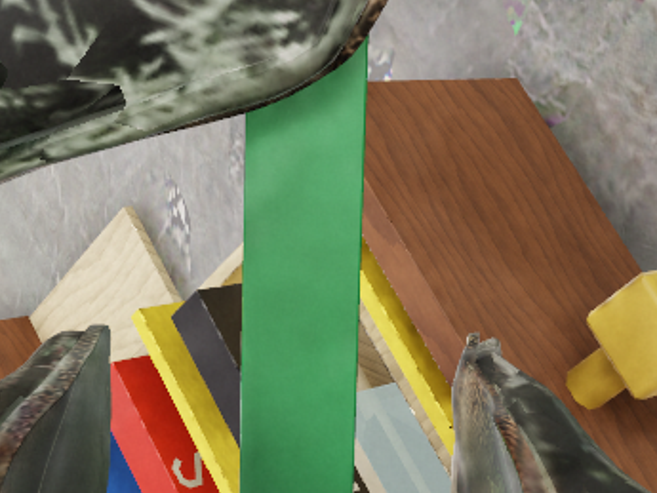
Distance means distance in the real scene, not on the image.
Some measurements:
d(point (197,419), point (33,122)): 21.6 cm
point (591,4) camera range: 35.8 cm
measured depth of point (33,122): 13.9 cm
